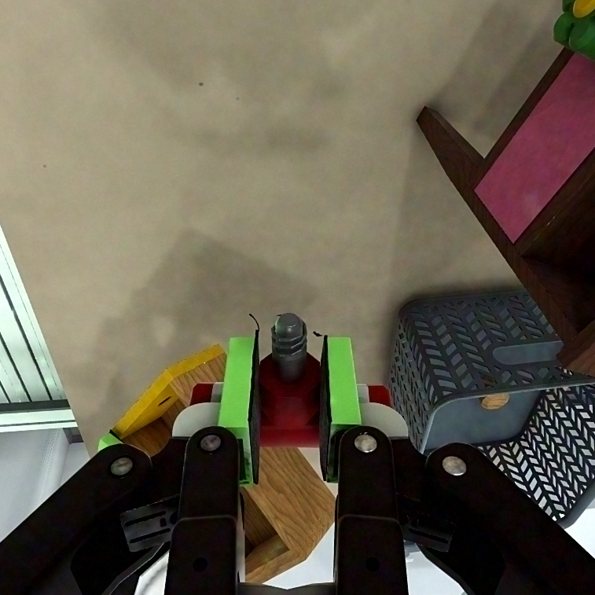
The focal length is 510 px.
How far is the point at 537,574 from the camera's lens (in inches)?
3.59

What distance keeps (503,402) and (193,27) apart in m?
0.498

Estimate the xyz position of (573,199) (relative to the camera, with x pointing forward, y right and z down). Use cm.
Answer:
(23.3, 12.6, -4.5)

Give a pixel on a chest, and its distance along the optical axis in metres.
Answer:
[571, 251], 0.255 metres

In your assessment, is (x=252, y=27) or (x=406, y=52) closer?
(x=252, y=27)

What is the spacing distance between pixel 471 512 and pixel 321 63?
31.9cm

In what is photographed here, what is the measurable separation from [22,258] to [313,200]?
9.63 inches

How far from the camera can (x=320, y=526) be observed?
1.041 ft

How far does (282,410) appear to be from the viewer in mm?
150

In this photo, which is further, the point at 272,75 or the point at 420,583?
the point at 420,583

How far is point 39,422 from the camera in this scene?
0.783m

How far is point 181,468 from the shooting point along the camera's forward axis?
0.117 m

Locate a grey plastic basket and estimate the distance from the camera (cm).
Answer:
(472, 334), 46.9 cm

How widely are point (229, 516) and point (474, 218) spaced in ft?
1.349

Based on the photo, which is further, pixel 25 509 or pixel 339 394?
pixel 25 509

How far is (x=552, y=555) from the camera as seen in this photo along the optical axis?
93 millimetres

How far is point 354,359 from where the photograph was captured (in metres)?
0.565

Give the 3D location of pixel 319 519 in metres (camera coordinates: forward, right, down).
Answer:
(0.320, 0.014, 0.139)

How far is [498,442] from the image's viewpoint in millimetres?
708
